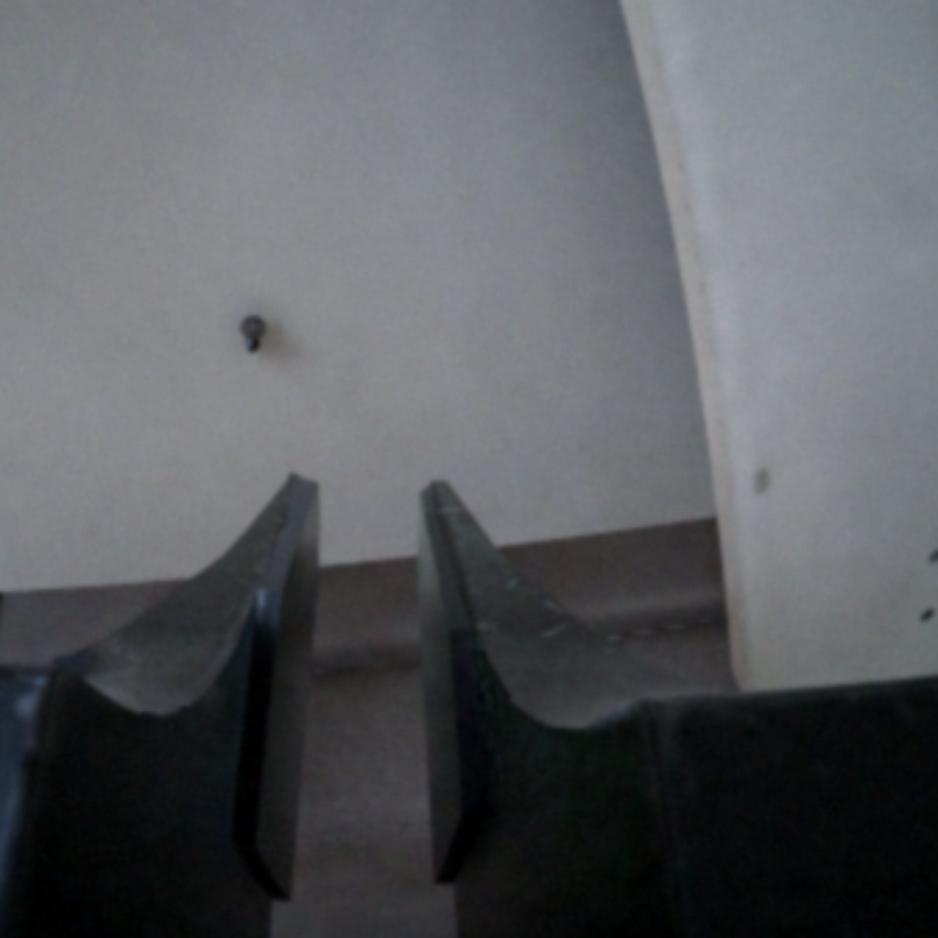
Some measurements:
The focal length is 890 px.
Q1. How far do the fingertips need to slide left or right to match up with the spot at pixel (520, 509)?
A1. right: 4.7 cm

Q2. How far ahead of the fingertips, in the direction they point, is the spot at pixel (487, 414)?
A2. approx. 7.2 cm

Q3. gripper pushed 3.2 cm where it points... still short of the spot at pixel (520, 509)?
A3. yep

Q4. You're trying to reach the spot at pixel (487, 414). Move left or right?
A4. right

